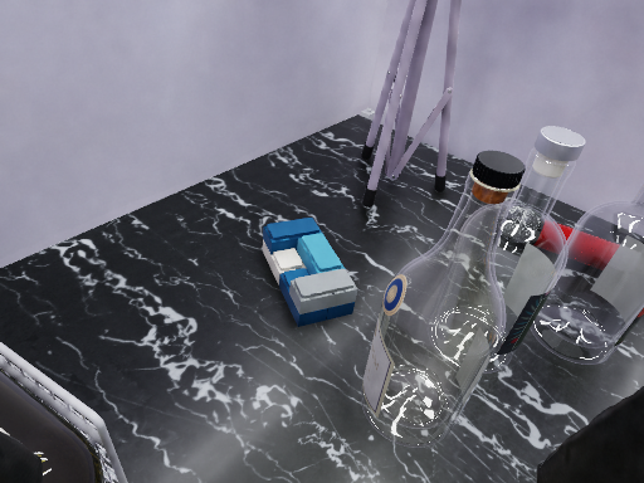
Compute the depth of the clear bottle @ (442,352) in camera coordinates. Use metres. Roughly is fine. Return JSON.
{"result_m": 0.32}
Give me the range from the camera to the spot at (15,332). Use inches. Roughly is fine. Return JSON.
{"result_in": 18}
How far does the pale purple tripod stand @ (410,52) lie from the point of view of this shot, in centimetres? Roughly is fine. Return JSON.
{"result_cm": 57}
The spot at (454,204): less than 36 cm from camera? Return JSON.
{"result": false}
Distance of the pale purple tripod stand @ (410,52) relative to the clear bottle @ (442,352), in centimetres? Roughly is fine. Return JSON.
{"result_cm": 40}
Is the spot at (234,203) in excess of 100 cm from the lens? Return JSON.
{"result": false}
